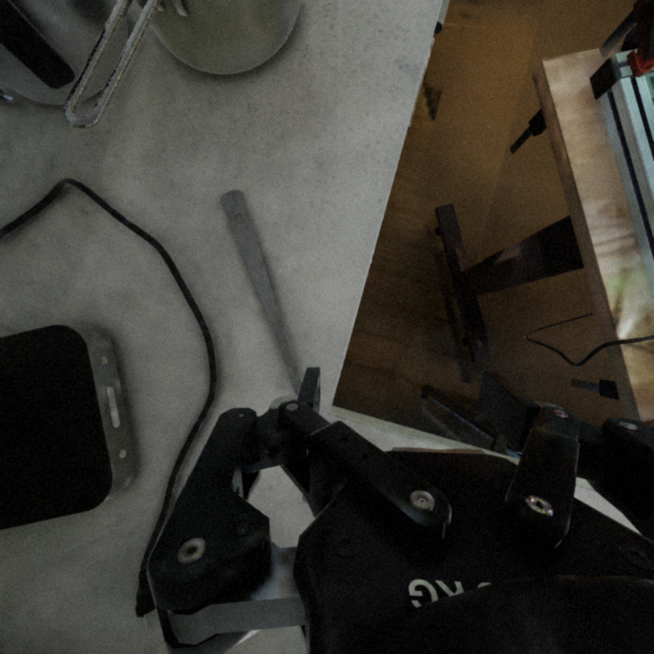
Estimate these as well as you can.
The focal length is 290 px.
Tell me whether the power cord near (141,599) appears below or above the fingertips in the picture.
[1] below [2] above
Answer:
[1]
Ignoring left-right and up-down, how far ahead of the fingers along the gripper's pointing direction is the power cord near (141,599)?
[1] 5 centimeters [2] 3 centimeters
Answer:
[2]
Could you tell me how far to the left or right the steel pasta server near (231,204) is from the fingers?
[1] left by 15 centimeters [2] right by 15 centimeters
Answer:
[1]
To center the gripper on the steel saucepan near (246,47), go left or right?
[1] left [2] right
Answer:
[1]
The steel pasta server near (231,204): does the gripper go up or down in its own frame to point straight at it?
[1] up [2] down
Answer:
[1]
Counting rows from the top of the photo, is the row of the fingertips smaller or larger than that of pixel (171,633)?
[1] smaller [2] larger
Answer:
[1]
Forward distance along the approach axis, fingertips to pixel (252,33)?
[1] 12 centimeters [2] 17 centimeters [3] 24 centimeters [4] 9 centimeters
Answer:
[2]
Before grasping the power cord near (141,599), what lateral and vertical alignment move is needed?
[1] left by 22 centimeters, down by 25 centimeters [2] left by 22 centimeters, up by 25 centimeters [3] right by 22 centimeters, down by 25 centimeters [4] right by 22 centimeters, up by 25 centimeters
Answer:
[1]
